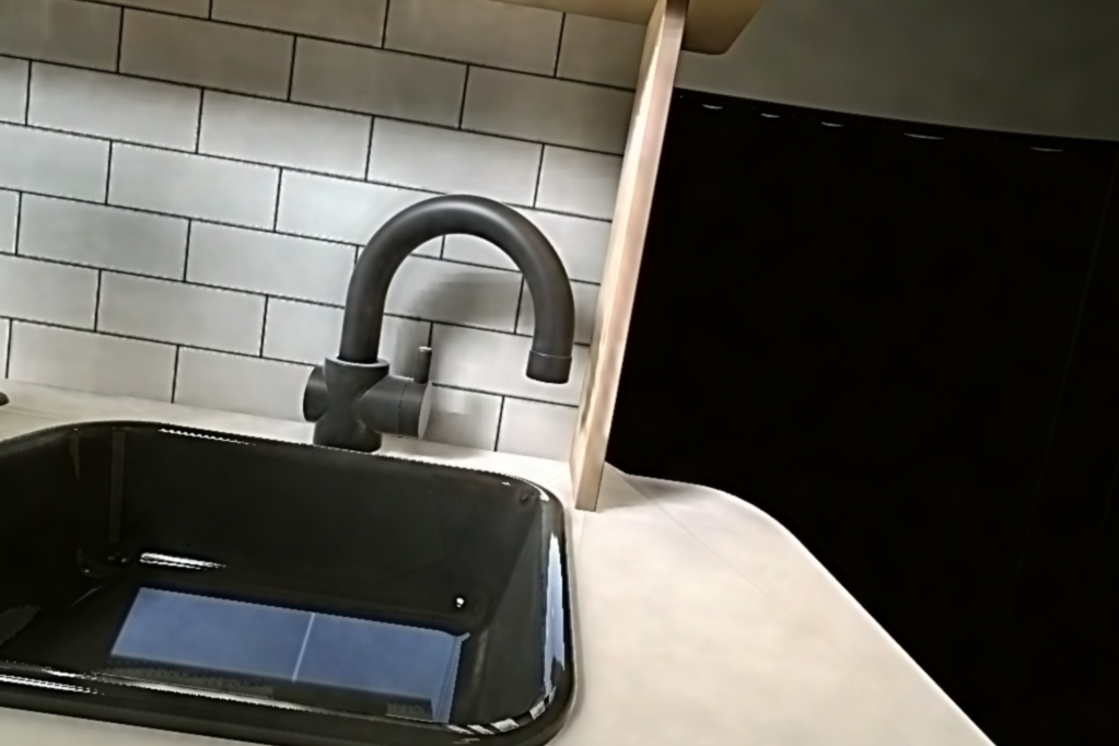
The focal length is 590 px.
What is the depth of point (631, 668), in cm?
16.9
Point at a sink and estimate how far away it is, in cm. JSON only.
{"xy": [416, 672], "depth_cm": 24.2}
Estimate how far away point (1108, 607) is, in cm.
103.1
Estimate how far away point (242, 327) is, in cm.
34.9
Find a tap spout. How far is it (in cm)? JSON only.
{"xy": [418, 217], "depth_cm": 29.4}
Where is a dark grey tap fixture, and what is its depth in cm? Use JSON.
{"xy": [418, 418], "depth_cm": 31.0}
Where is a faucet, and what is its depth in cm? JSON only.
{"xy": [341, 417], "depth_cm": 30.8}
